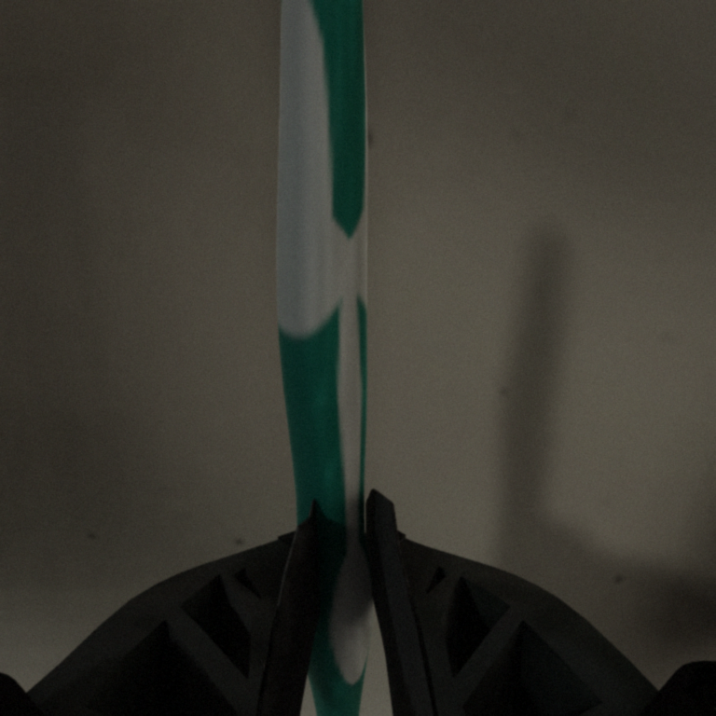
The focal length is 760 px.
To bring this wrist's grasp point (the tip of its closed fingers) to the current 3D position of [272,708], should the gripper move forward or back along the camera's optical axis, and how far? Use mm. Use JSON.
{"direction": "back", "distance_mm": 50}

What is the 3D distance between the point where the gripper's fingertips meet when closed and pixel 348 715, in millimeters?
33

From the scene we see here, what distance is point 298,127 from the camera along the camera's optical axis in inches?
3.29

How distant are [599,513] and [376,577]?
0.108m

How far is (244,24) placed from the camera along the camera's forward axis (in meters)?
0.143

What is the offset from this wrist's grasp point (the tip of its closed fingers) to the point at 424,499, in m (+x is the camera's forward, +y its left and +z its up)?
(0.072, -0.021, -0.011)

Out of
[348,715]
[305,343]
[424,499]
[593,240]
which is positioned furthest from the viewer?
[424,499]

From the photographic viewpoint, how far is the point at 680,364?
0.182 meters

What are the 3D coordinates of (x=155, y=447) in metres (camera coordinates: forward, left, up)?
(0.185, 0.049, -0.022)

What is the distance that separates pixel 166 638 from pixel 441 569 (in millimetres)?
34

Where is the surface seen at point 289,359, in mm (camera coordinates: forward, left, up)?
(97, 9, 0)

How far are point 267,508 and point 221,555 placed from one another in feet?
0.065

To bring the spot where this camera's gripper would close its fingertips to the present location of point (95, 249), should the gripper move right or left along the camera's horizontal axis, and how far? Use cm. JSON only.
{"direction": "left", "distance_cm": 5.1}

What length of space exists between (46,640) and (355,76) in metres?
0.191

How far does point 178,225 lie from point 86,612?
0.115 metres

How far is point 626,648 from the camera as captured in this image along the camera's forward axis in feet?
0.742

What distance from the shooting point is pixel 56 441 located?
0.600ft

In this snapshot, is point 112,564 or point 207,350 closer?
point 207,350

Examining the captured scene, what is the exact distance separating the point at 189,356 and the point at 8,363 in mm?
41

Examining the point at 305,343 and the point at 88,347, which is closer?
the point at 305,343

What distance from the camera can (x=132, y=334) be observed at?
17.1 cm

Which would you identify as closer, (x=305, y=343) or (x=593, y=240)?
(x=305, y=343)

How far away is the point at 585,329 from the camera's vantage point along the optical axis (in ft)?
0.577

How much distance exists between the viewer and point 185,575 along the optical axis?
92mm

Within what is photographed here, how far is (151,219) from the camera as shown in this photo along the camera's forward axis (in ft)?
0.521

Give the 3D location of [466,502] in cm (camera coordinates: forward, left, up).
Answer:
(19.8, -2.8, -3.7)

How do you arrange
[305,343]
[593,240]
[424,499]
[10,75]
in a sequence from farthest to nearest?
1. [424,499]
2. [593,240]
3. [10,75]
4. [305,343]
